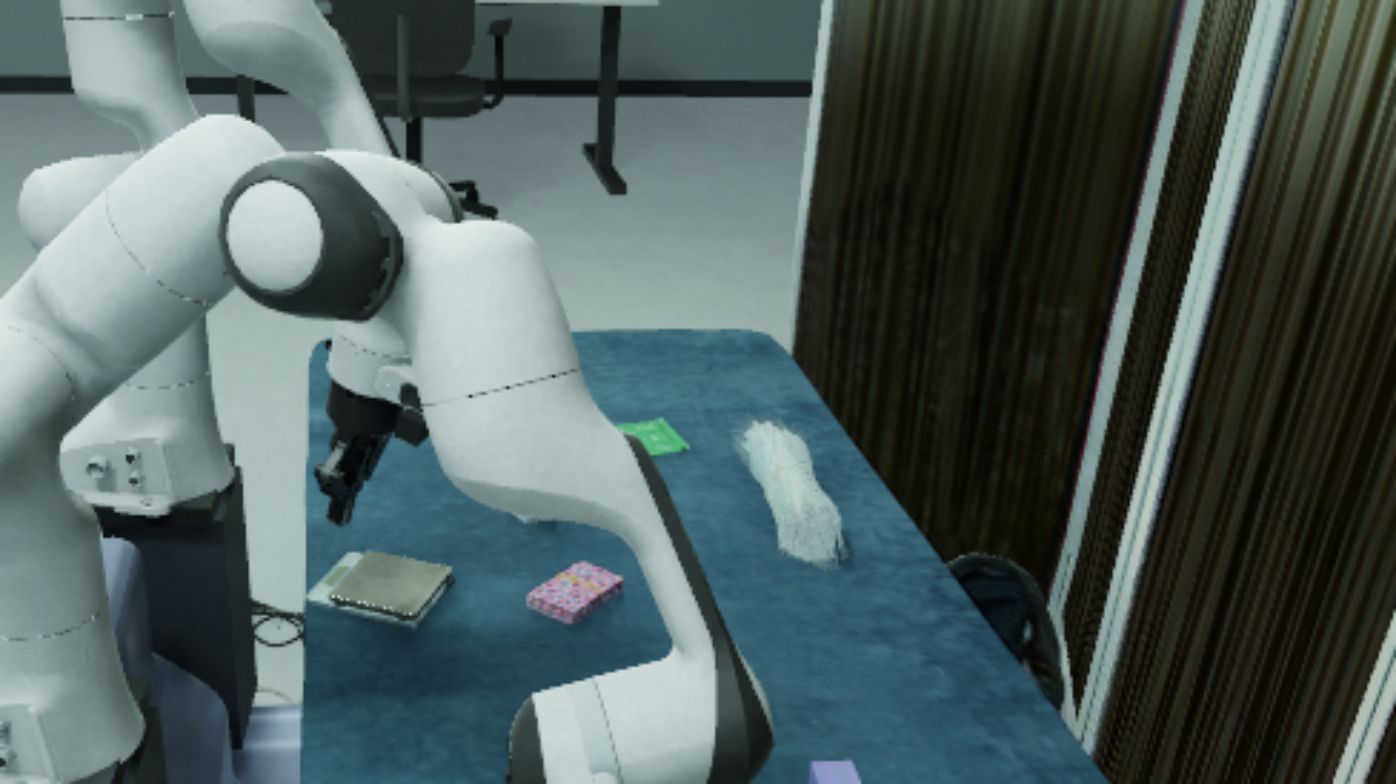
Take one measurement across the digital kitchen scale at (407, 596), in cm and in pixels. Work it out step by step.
True size ~ 12.9 cm
Opposite edges: (326, 575), (439, 599)
Size in pixels = sqrt((439 - 326)**2 + (599 - 575)**2) = 116 px
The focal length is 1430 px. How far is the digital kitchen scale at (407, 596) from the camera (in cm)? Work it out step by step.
Depth = focal length * true size / size in pixels = 1430 * 12.9 / 116 = 159.0 cm
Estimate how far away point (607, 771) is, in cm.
94.5
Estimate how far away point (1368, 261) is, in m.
1.361
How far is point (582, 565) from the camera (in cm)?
155.5
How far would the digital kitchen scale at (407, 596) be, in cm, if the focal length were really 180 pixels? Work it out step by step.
Depth = focal length * true size / size in pixels = 180 * 12.9 / 116 = 20.0 cm
